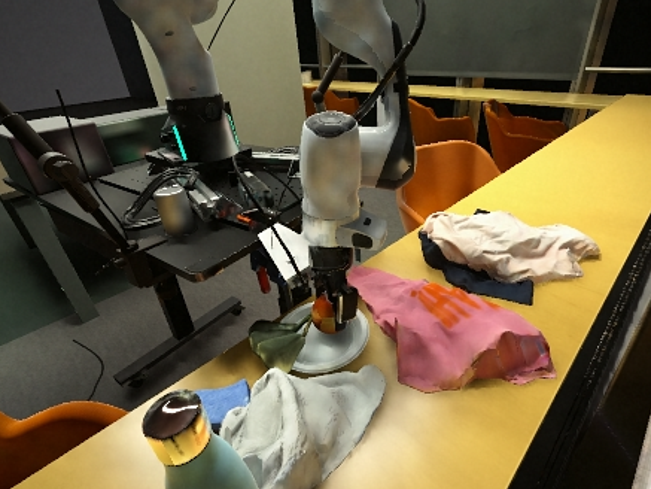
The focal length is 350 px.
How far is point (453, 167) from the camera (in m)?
1.559
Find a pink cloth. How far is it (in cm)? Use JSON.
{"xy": [441, 351], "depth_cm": 56.0}
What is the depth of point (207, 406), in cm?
51.1
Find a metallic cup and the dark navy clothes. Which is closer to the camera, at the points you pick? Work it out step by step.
Metallic cup: pixel (180, 210), depth ≈ 63.0 cm
Dark navy clothes: pixel (490, 286), depth ≈ 73.1 cm
Depths: 63.0 < 73.1
Closer to the camera: metallic cup
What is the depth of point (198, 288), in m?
2.037
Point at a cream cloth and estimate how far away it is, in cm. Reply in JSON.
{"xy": [486, 239], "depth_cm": 79.6}
